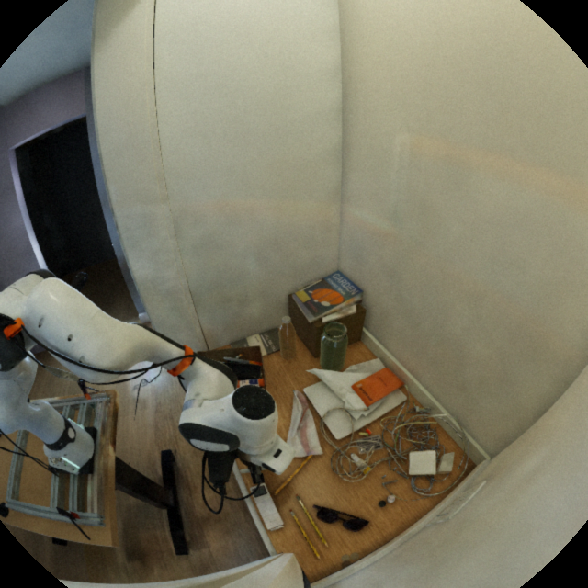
Input: Say the depth of the green glass jar @ (x=330, y=351). Measure in cm.
Output: Roughly 80.8 centimetres.
Input: Find the distance between the tangled cables @ (x=397, y=435) and the camera. Measure in cm.
Output: Roughly 61.8 centimetres.
Input: The crumpled white paper @ (x=308, y=445) or pixel (x=453, y=262), which one's closer?
Output: Pixel (x=453, y=262).
Input: What distance is pixel (x=251, y=96) from the camera at in cm?
Output: Roughly 57.4 centimetres.
Input: For this image, determine the depth of pixel (x=447, y=290). Measure in cm.
Output: Roughly 56.9 centimetres.
Input: From the camera's point of view, which is nearer: pixel (x=327, y=568) or pixel (x=458, y=388)?
Output: Pixel (x=327, y=568).
Input: distance camera pixel (x=139, y=533)
Measure in cm.
Output: Roughly 75.2 centimetres.
Input: What depth does the camera see pixel (x=118, y=207) at in cm?
Output: Roughly 55.6 centimetres.
